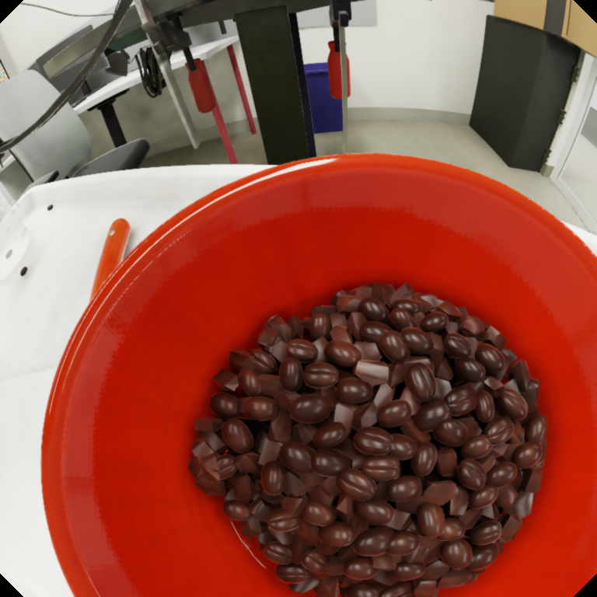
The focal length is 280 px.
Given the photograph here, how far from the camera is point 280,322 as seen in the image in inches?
3.68

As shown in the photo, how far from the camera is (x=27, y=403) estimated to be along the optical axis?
0.098 m

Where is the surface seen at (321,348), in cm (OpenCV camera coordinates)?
(0.7, 1.5, 8.5)

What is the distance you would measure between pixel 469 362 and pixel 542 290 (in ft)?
0.113

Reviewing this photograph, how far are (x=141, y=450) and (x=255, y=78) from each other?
17.03 inches

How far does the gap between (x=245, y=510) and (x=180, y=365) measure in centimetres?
4.9

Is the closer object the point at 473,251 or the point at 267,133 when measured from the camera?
the point at 473,251

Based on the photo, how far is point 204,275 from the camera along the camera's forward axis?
0.078 metres

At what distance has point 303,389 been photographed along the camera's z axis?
9.1 cm

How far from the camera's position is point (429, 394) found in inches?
2.69

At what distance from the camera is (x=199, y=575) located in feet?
0.150

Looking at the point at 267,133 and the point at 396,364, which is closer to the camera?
the point at 396,364

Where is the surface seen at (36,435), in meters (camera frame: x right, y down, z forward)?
(-0.137, 0.072, 0.087)

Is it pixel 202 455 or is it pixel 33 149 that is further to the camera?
pixel 33 149

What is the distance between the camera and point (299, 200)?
0.080 m

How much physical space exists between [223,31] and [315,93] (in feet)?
2.181

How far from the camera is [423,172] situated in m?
0.073

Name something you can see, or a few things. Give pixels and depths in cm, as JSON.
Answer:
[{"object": "beans", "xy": [374, 507], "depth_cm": 5.5}]
